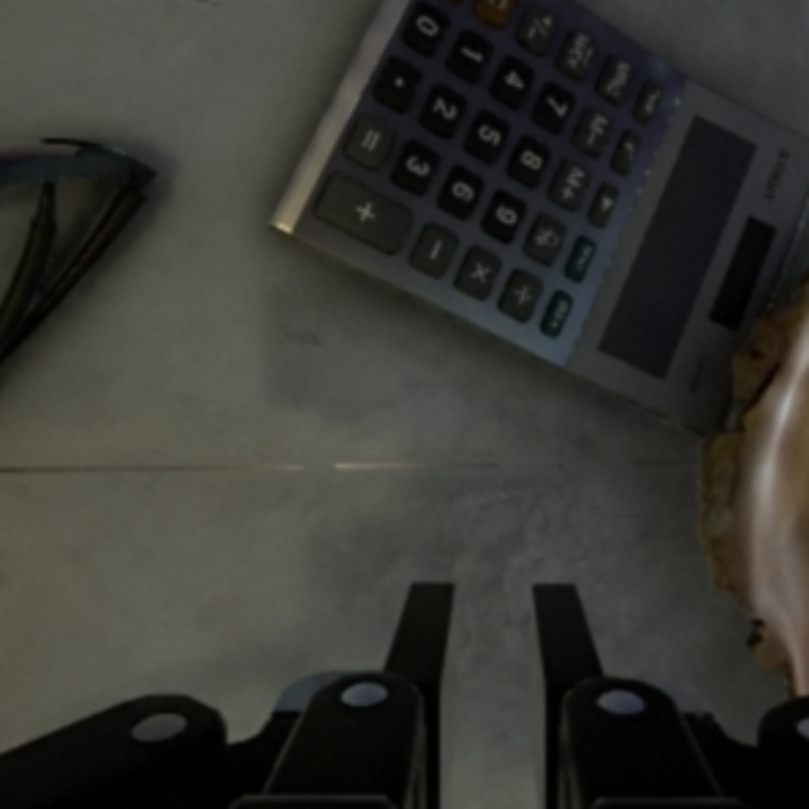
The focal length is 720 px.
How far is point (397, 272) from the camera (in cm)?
19.2
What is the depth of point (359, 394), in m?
0.200
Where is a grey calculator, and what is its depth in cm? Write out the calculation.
Position in the image: (430, 137)
Opposite edges: (350, 67), (781, 283)
Size in pixels = sqrt((781 - 350)**2 + (283 - 67)**2) = 482 px
Physical size ~ 13.9 cm
Distance = focal length * physical size / size in pixels = 720 * 13.9 / 482 = 20.8 cm
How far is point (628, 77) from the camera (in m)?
0.213
